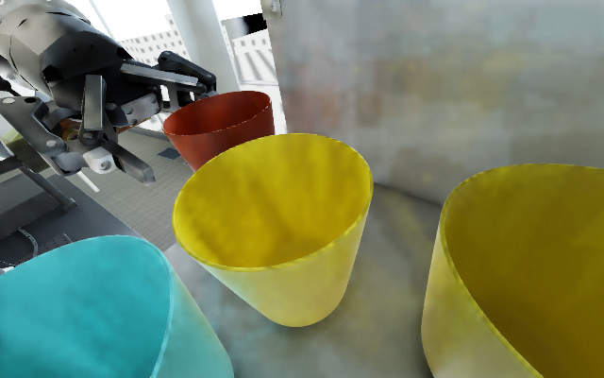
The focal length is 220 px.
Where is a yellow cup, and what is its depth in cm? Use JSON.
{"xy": [301, 259], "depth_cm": 6.1}
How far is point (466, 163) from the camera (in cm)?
14.5
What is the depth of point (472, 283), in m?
0.114
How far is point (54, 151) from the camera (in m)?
0.142
